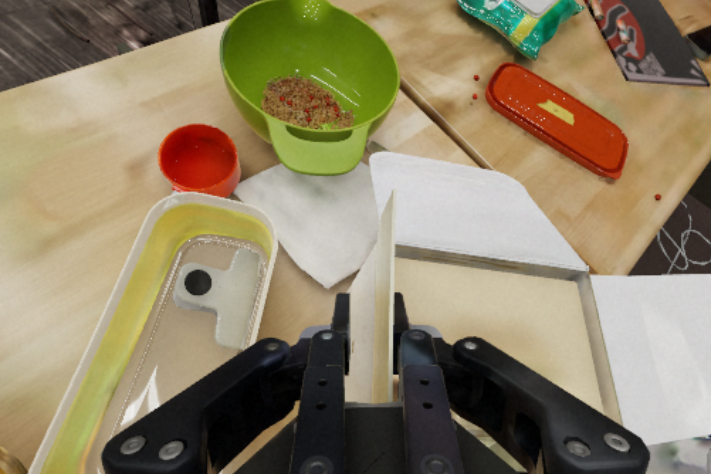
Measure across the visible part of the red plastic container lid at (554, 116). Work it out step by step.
Physical size ≈ 24.5 cm
Opposite edges: (491, 77), (625, 161)
Apparent size = √((625 − 491)² + (161 − 77)²) = 158 px
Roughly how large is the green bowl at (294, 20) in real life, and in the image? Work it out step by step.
Physical size ≈ 18.4 cm
Opposite edges: (222, 31), (379, 127)
Apparent size = √((379 − 222)² + (127 − 31)²) = 184 px
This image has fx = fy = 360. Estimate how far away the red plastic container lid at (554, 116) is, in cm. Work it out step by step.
Depth = focal length × physical size ÷ apparent size = 360 × 24.5 ÷ 158 = 55.8 cm
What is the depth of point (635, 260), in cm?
48.6
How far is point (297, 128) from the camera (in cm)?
33.0
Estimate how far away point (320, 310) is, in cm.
35.9
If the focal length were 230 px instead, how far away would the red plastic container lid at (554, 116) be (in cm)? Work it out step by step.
Depth = focal length × physical size ÷ apparent size = 230 × 24.5 ÷ 158 = 35.7 cm
